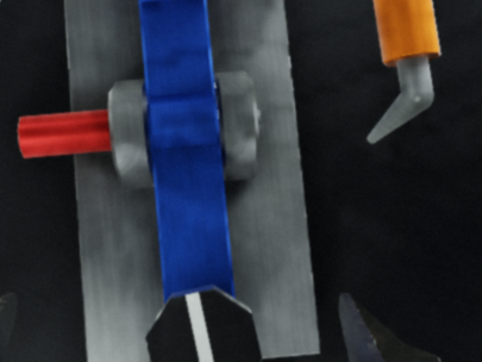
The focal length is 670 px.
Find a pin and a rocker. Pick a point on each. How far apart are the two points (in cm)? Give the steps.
Pin: at (57, 132), depth ≈ 17.5 cm
Rocker: at (189, 167), depth ≈ 17.3 cm
Offset in the image plane ≈ 3.6 cm
Depth offset = 17.5 - 17.3 = 0.2 cm
Straight-line distance = sqrt(offset in the image plane^2 + depth offset^2) = sqrt(3.6^2 + 0.2^2) = 3.6 cm
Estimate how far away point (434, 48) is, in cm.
10.8
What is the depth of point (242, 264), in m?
0.19
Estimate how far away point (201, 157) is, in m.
0.17
